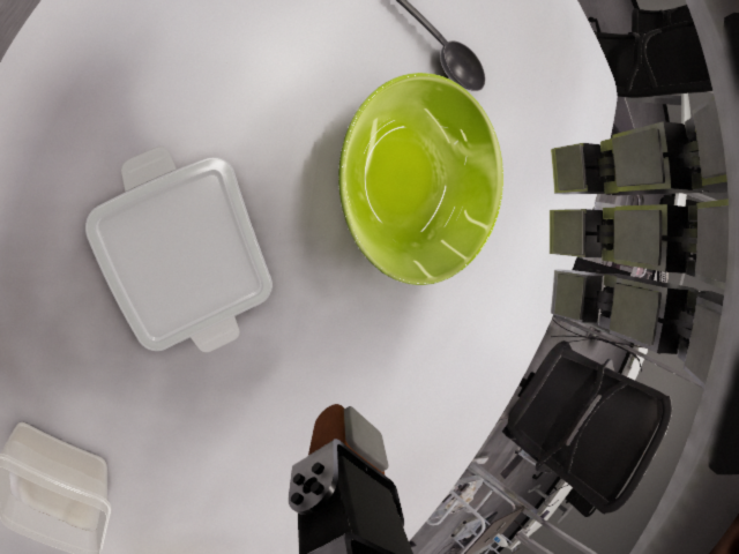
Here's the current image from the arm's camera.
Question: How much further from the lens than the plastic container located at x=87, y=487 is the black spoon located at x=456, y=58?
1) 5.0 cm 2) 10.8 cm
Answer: 2

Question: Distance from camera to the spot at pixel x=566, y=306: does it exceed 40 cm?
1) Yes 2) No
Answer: 2

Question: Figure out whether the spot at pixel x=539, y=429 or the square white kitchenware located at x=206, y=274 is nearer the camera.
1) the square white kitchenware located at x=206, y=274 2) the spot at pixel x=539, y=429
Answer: 1

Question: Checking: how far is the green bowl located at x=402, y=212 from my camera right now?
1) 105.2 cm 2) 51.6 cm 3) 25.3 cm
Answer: 3

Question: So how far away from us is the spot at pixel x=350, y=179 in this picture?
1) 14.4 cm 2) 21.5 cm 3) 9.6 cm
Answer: 2

